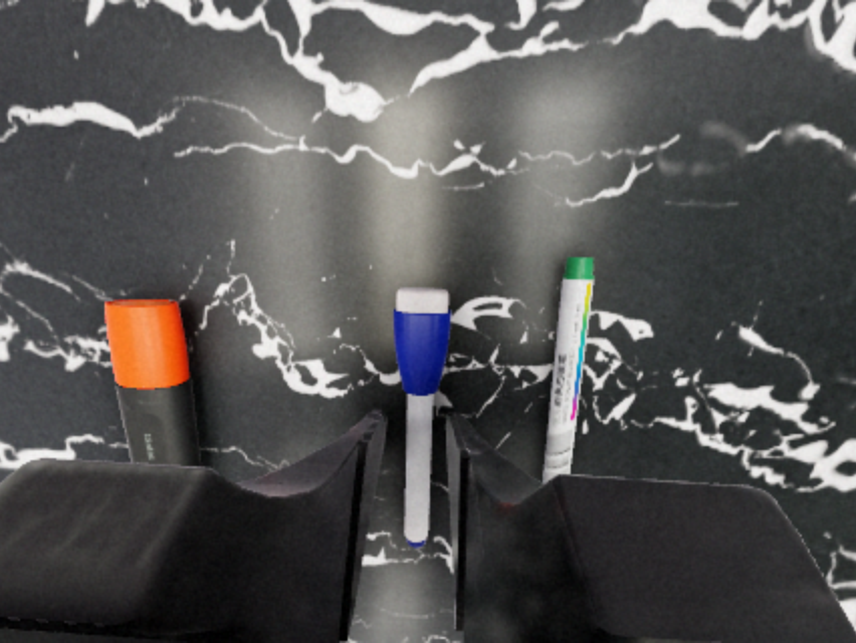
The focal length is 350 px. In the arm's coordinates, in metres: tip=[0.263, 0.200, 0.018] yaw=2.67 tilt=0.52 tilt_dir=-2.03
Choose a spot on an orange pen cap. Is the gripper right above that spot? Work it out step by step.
Orange pen cap: at (145, 330)
Spot straight below the gripper: (420, 400)
Error right in the image ≈ -0.102 m
Error up in the image ≈ 0.029 m
Image right, in the arm's axes = (cos(yaw), sin(yaw)) = (cos(2.67), sin(2.67)) = (-0.891, 0.454)
Image up, in the arm's axes = (-sin(yaw), cos(yaw)) = (-0.454, -0.891)
Move = error right × image right + error up × image up = -0.102 × (-0.891, 0.454) + 0.029 × (-0.454, -0.891) = (0.078, -0.072) m
New position = tip + move = (0.263, 0.200) + (0.078, -0.072) = (0.341, 0.128) m
Length of the move = √(0.078² + (-0.072)²) = 0.106 m
Lined up (within 0.02 m)? 0.106 ≥ 0.02, so no
